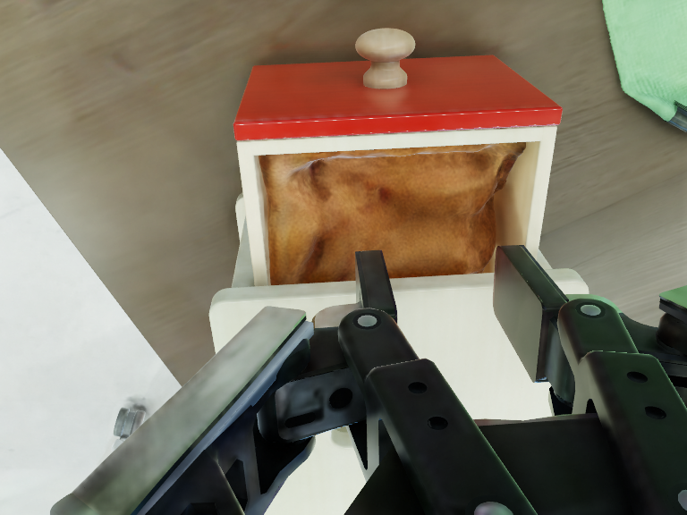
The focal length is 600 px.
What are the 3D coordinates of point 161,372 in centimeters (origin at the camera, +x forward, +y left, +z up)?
(128.9, 39.3, -24.8)

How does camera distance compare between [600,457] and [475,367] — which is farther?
[475,367]

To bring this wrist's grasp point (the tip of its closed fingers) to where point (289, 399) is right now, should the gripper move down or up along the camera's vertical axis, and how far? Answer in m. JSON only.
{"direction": "down", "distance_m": 0.023}

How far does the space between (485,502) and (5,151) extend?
0.308m

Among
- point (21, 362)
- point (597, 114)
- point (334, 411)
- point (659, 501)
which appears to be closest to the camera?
point (659, 501)

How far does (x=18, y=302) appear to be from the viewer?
46.64 inches

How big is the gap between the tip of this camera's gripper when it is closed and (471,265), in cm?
8.6

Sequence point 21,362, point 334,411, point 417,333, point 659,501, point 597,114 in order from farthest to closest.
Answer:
point 21,362
point 597,114
point 417,333
point 334,411
point 659,501

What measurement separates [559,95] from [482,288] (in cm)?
13.4

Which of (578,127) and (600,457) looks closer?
(600,457)

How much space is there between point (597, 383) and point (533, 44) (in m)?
0.235

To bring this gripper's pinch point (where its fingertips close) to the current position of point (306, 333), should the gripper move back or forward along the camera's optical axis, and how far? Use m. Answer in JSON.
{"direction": "back", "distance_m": 0.052}

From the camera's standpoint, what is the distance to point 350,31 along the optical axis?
28.3 centimetres

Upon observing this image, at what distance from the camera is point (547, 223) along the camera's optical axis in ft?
1.120

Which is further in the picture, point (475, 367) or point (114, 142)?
point (114, 142)

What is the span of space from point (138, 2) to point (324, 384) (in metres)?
0.226

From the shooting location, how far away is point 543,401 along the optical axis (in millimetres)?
259

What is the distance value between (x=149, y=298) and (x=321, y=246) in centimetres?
15.3

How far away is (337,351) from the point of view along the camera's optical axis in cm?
12.4

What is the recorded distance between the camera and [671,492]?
2.94 inches

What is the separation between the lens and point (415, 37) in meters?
0.286

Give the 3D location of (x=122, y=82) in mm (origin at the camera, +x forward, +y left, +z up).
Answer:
(289, 107, 85)

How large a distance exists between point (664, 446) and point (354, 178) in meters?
0.178

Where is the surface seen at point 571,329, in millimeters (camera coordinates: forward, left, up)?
(120, -46, -14)

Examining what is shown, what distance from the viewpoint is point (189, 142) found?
30.6cm

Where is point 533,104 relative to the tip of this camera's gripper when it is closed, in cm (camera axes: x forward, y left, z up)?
(4.0, -4.0, 5.9)

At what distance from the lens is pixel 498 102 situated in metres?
0.214
